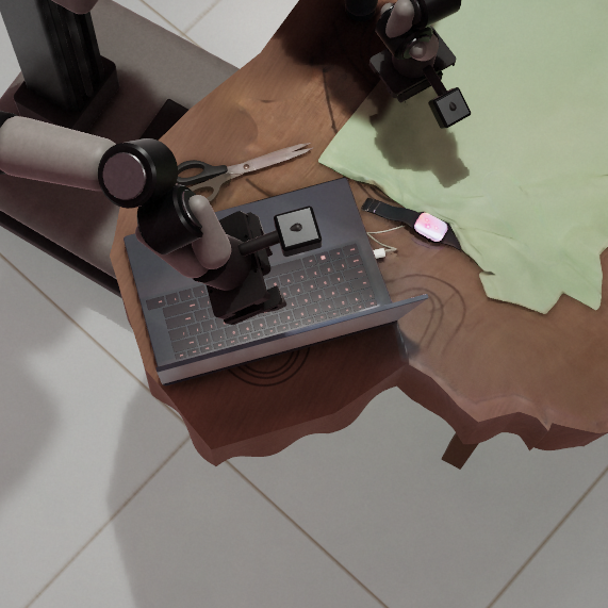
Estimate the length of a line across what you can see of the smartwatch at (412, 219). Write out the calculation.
Physical size ≈ 14.0 cm
Opposite edges: (367, 198), (457, 241)
Apparent size = sqrt((457 - 367)^2 + (241 - 198)^2) = 100 px
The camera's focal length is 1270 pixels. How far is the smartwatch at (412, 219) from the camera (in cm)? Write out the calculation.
Distance = focal length * physical size / apparent size = 1270 * 14.0 / 100 = 177.8 cm
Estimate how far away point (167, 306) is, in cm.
171.7
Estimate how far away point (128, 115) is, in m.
2.378
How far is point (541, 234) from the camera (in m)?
1.762
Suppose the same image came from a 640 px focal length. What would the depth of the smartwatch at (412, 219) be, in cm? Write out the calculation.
Distance = focal length * physical size / apparent size = 640 * 14.0 / 100 = 89.6 cm
